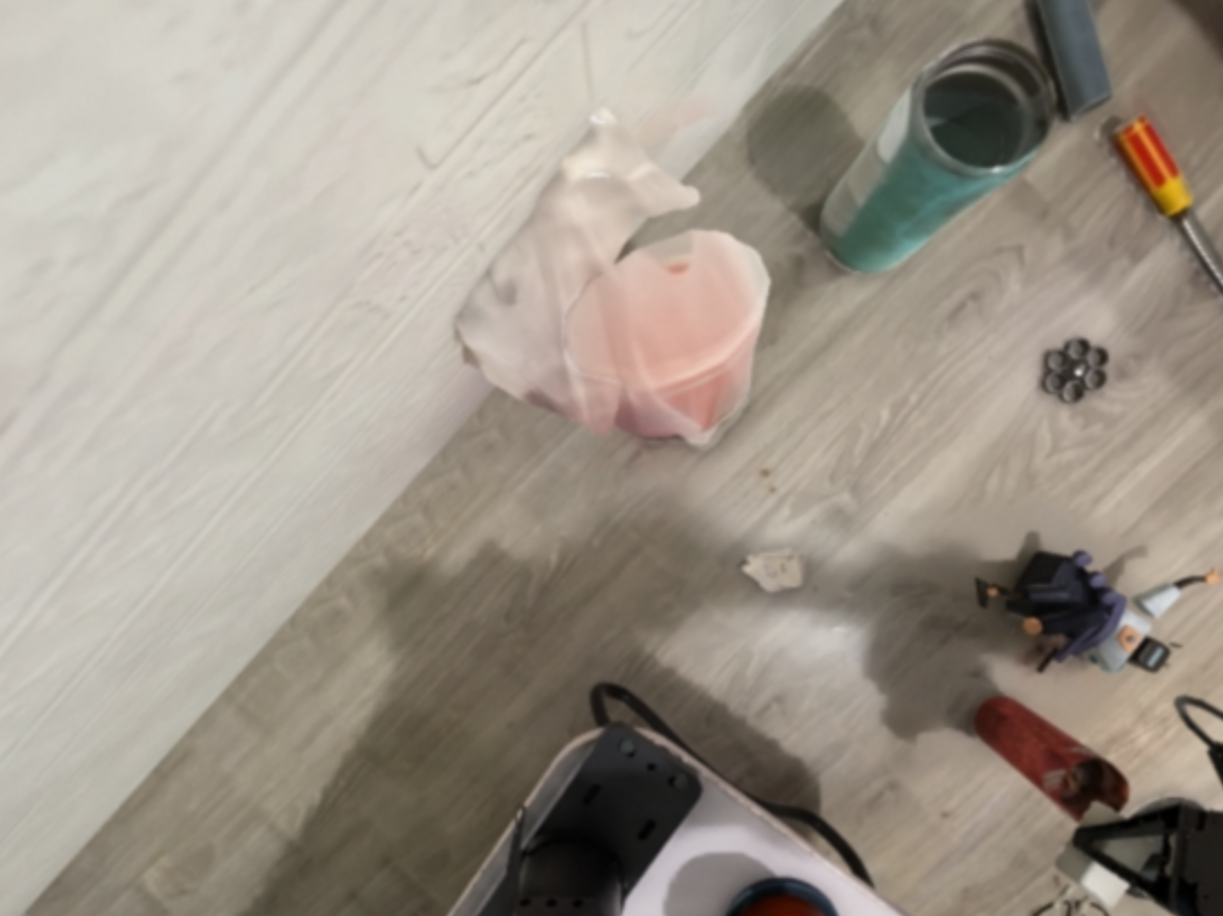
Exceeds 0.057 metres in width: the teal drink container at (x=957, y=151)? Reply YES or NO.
YES
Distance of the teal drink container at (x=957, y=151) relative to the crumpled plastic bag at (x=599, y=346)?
0.353 metres
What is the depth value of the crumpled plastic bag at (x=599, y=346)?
0.405 metres
